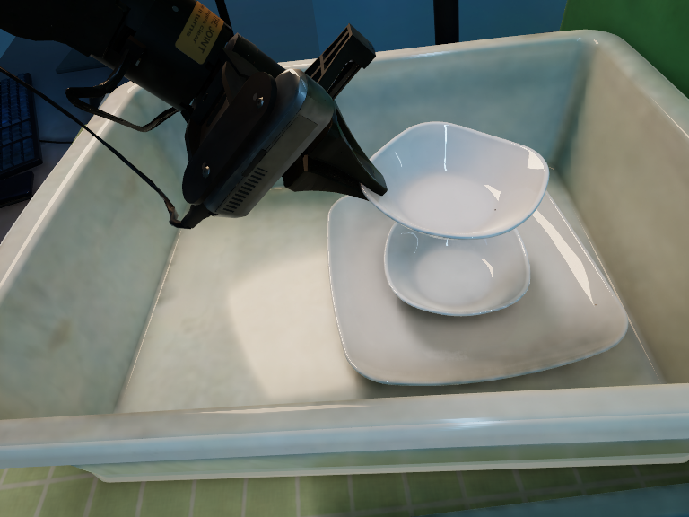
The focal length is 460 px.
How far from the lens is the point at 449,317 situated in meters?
0.40

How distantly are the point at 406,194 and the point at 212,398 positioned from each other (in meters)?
0.23

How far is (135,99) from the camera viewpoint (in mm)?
479

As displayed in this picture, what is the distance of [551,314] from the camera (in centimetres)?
39.4

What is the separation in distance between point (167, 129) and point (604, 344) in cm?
48.4

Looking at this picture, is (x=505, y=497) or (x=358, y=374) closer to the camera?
(x=505, y=497)

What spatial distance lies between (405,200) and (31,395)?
0.980 ft

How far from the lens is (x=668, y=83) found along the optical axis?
0.38 m

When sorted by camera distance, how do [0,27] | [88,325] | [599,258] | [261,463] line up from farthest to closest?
[599,258]
[88,325]
[261,463]
[0,27]

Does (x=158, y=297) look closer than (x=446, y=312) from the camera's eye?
No

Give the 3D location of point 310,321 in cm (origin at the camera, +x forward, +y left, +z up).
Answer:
(42.7, 3.2, -5.9)

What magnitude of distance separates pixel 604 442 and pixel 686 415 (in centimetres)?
9.8

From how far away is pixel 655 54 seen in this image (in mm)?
399

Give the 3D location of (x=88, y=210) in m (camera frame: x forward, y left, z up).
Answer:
(0.390, 0.219, 0.041)

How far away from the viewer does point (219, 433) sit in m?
0.21

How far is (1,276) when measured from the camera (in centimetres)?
30.6

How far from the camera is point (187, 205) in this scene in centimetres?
56.2
